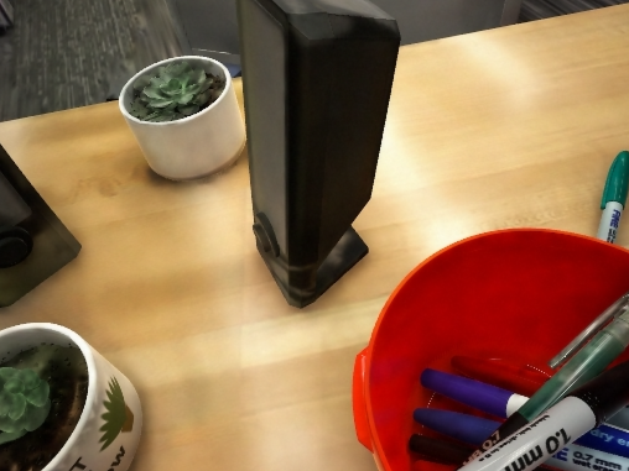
I want to know how far the black capped marker at 568,413 is from the camera.
(a) 27.8 centimetres
(b) 8.8 centimetres
(c) 15.6 centimetres
(d) 4.9 centimetres
Answer: (c) 15.6 centimetres
Who is nearer to the camera, the white pot at 157,111 or the black speaker at 295,160?
(a) the black speaker
(b) the white pot
Answer: (a) the black speaker
What is the distance between the black capped marker at 568,413 and the white pot at 157,111, measured point to point?
(a) 28.9 centimetres
(b) 20.0 centimetres
Answer: (a) 28.9 centimetres
Which of the spot at pixel 378,148 and the spot at pixel 139,87 is at the front, depth-wise?
(a) the spot at pixel 378,148
(b) the spot at pixel 139,87
Answer: (a) the spot at pixel 378,148
